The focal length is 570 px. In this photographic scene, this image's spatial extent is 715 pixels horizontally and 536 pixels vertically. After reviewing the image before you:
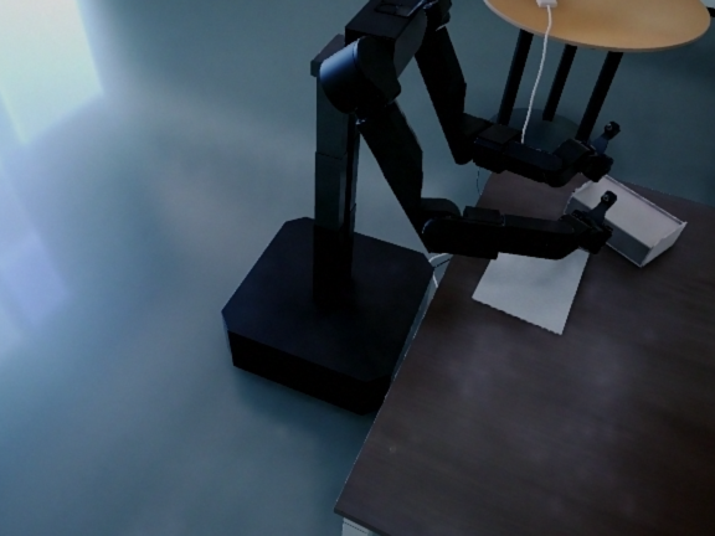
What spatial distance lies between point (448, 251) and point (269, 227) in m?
1.428

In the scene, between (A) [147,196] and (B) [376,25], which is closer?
(B) [376,25]

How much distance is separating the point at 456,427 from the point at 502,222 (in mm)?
433

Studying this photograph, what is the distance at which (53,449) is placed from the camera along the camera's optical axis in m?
1.774

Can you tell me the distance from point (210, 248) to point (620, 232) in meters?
1.615

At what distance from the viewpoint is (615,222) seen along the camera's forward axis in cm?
142.7

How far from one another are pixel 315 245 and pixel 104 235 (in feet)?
3.891

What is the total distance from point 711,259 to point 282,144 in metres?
2.064

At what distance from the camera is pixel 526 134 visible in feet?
10.210

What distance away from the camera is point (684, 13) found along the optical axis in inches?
99.19

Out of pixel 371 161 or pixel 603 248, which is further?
pixel 371 161

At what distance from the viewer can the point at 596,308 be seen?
52.18 inches

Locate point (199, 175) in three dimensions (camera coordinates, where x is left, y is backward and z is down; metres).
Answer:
(0.768, -2.735, -0.449)

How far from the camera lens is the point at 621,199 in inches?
58.76

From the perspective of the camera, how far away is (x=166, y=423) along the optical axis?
6.095 ft

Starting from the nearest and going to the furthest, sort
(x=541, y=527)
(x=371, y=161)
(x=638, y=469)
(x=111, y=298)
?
(x=541, y=527)
(x=638, y=469)
(x=111, y=298)
(x=371, y=161)

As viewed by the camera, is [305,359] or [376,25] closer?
[376,25]

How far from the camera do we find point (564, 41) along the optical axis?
2.298 metres

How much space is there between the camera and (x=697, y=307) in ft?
4.418

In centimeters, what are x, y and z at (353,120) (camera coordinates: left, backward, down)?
(1.2, -149.7, -38.8)

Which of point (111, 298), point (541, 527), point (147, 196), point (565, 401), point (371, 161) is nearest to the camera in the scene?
point (541, 527)

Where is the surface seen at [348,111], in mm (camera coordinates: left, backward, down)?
(19, -1155, -320)

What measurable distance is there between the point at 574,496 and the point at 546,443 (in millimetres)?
103
